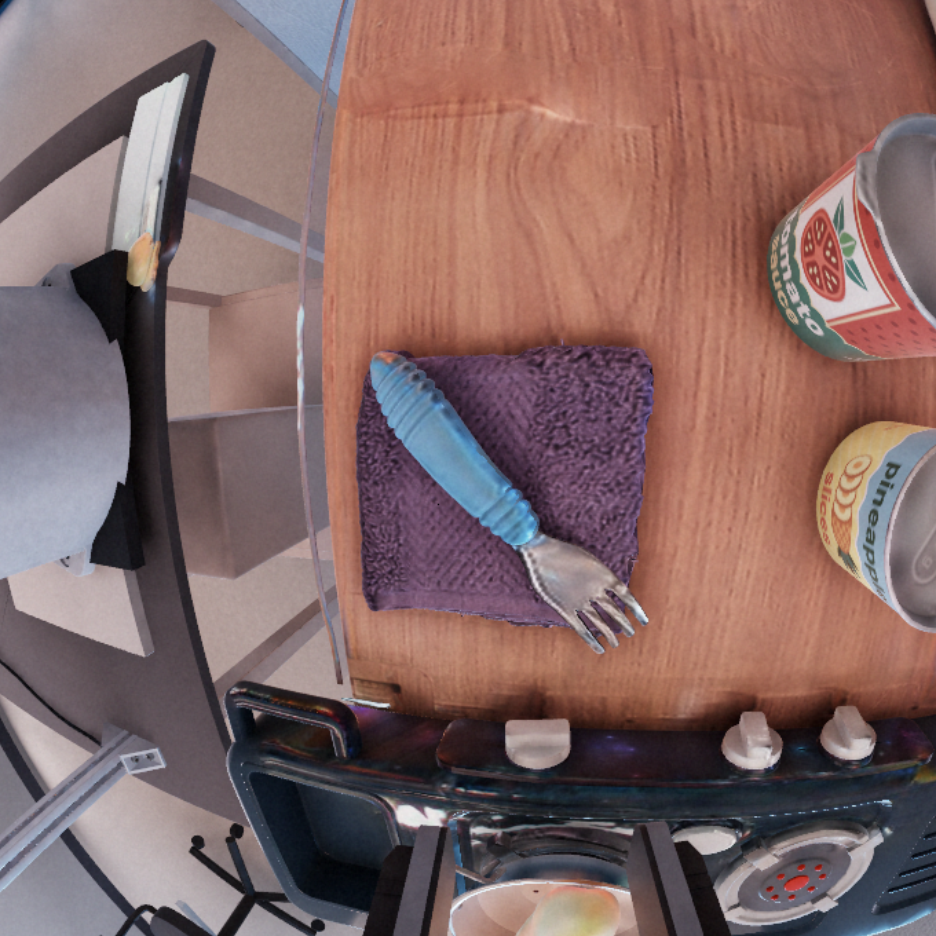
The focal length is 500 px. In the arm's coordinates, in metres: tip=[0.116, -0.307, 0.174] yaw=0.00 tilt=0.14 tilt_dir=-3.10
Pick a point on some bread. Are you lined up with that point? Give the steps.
Bread: at (566, 931)
Where the gripper would land: (569, 647)
Error right in the picture ≈ 0.007 m
Error up in the picture ≈ -0.061 m
Picture right, in the arm's axes = (cos(yaw), sin(yaw)) = (cos(0.00), sin(0.00)) = (1.000, 0.000)
Picture up, in the arm's axes = (-sin(yaw), cos(yaw)) = (0.000, 1.000)
Move = error right × picture right + error up × picture up = 0.007 × (1.000, 0.000) + (-0.061) × (0.000, 1.000) = (0.007, -0.061) m
Goal = tip + move = (0.116, -0.307) + (0.007, -0.061) = (0.123, -0.368) m
Length of the move = √(0.007² + (-0.061)²) = 0.061 m
Lined up (within 0.02 m)? 0.061 ≥ 0.02, so no
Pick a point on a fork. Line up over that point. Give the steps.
Fork: at (548, 570)
Where the gripper would land: (569, 647)
Error right in the picture ≈ -0.008 m
Error up in the picture ≈ 0.040 m
Picture right, in the arm's axes = (cos(yaw), sin(yaw)) = (cos(0.00), sin(0.00)) = (1.000, 0.000)
Picture up, in the arm's axes = (-sin(yaw), cos(yaw)) = (0.000, 1.000)
Move = error right × picture right + error up × picture up = -0.008 × (1.000, 0.000) + 0.040 × (0.000, 1.000) = (-0.008, 0.040) m
Goal = tip + move = (0.116, -0.307) + (-0.008, 0.040) = (0.108, -0.267) m
Length of the move = √((-0.008)² + 0.040²) = 0.041 m
Lined up before the move (within 0.02 m)? 0.041 ≥ 0.02, so no
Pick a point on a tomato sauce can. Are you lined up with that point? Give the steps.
Tomato sauce can: at (865, 280)
Where the gripper would land: (569, 647)
Error right in the picture ≈ 0.077 m
Error up in the picture ≈ 0.136 m
Picture right, in the arm's axes = (cos(yaw), sin(yaw)) = (cos(0.00), sin(0.00)) = (1.000, 0.000)
Picture up, in the arm's axes = (-sin(yaw), cos(yaw)) = (0.000, 1.000)
Move = error right × picture right + error up × picture up = 0.077 × (1.000, 0.000) + 0.136 × (0.000, 1.000) = (0.077, 0.136) m
Goal = tip + move = (0.116, -0.307) + (0.077, 0.136) = (0.193, -0.171) m
Length of the move = √(0.077² + 0.136²) = 0.156 m
Lined up (within 0.02 m)? 0.156 ≥ 0.02, so no
